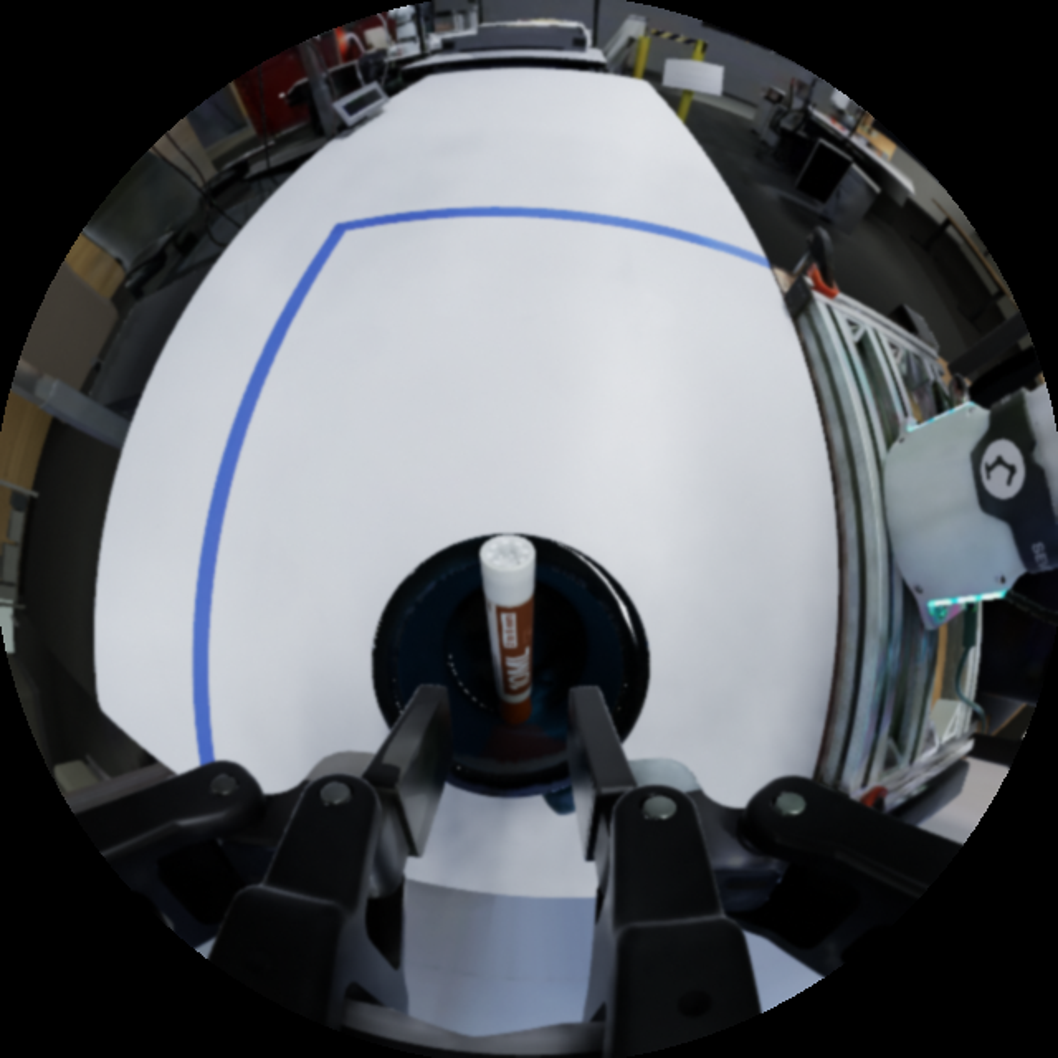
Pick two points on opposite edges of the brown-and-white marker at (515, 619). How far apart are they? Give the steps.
Physical size ~ 1.6 cm
Edges: (488, 619), (531, 619)
Size in the image = 531 - 488 = 43 px
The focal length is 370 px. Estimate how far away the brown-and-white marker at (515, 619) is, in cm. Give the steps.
Distance from the camera = focal length * physical size / size in the image = 370 * 1.6 / 43 = 13.8 cm
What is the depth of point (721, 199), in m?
0.317
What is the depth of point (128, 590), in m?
0.217
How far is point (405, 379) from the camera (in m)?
0.251
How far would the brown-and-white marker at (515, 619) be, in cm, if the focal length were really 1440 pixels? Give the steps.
Distance from the camera = focal length * physical size / size in the image = 1440 * 1.6 / 43 = 53.6 cm
